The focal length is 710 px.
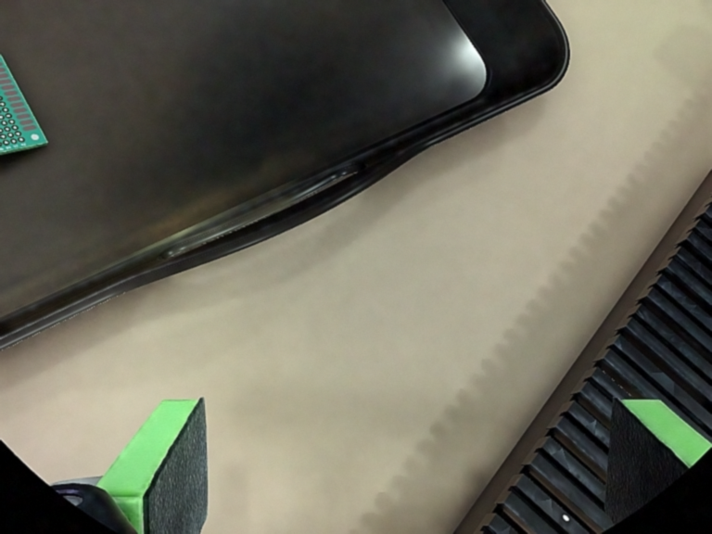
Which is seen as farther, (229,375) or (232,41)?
(232,41)

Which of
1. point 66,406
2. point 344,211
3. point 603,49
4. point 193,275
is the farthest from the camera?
point 603,49

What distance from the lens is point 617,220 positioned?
30.0 cm

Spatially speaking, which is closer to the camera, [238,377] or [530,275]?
[238,377]

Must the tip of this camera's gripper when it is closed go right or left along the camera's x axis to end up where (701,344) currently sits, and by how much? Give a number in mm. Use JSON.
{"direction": "right", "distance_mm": 116}

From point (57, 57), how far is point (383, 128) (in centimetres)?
12.5

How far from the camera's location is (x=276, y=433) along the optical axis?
0.241 m

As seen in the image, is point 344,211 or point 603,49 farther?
point 603,49

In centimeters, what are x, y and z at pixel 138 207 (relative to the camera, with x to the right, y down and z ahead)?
(-7.7, -2.1, 25.2)

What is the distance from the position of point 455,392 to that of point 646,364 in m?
0.067

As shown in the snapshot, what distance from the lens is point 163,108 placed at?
26.6cm

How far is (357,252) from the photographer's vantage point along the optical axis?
10.57 inches

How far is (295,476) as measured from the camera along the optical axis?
0.238m

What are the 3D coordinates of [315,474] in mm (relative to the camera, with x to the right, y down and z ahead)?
(-14, 70, 240)

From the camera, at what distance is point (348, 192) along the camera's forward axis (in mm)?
227

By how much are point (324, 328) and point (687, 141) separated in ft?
0.628

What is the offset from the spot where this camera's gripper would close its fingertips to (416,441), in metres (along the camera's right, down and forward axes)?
(0.012, 0.029, 0.113)

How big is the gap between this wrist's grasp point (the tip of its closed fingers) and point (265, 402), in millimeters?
114

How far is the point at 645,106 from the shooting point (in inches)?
12.71

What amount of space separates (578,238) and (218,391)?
0.515 ft

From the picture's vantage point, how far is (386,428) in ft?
0.819

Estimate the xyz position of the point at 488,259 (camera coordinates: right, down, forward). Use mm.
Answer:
(52, -3, 280)

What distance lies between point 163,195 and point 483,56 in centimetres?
14.9

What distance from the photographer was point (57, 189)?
247mm

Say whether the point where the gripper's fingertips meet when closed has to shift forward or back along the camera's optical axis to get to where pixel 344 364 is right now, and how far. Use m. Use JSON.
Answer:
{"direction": "forward", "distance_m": 0.116}

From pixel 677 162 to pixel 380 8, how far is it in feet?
0.484

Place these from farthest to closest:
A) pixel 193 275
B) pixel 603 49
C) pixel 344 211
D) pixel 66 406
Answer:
1. pixel 603 49
2. pixel 344 211
3. pixel 193 275
4. pixel 66 406
